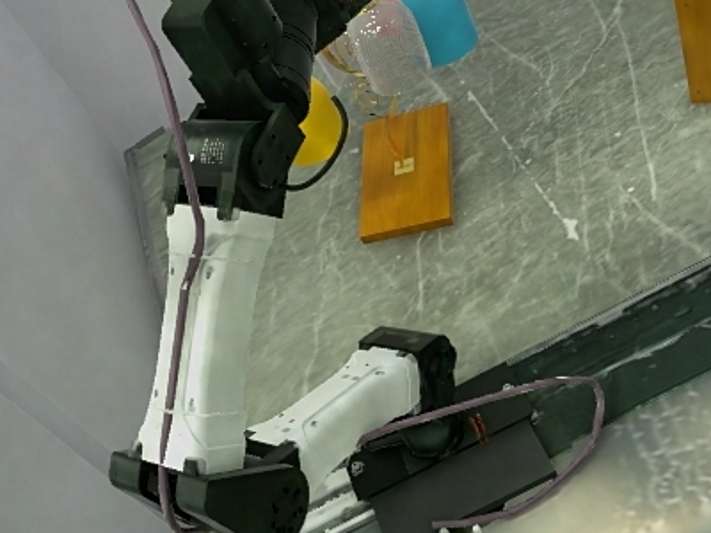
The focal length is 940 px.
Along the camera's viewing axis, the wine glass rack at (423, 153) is 1.2 m out.
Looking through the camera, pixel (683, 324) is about 1.0 m away.
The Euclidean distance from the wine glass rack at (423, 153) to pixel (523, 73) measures 0.2 m.
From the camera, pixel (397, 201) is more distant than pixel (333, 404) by 0.4 m.
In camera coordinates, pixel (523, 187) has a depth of 1.2 m.
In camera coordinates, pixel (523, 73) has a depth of 1.3 m.
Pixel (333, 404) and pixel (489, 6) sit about 0.8 m from each other.
